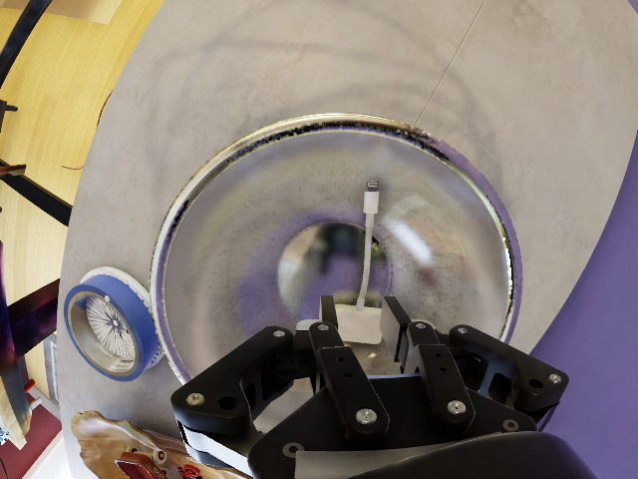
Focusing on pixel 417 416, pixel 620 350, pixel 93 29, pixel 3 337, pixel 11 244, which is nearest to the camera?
pixel 417 416

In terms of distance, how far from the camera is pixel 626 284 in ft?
0.524

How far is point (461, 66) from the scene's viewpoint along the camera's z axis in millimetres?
173

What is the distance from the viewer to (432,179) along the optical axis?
14.6cm

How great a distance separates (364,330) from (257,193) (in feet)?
0.388

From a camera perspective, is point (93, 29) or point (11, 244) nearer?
point (93, 29)

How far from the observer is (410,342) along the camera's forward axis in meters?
0.113

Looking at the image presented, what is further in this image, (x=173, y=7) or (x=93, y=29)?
(x=93, y=29)

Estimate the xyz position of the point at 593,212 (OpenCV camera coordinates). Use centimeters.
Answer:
(25.9, -2.6, 19.5)

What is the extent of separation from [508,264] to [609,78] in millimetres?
263

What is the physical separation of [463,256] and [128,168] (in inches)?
9.71

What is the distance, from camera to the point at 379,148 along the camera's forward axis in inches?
5.42

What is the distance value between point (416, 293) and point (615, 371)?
19.6 cm

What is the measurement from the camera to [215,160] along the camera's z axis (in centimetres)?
11.8

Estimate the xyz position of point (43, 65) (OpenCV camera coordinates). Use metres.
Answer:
(-1.316, -0.831, 0.799)

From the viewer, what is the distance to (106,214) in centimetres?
20.1

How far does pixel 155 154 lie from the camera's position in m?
0.191
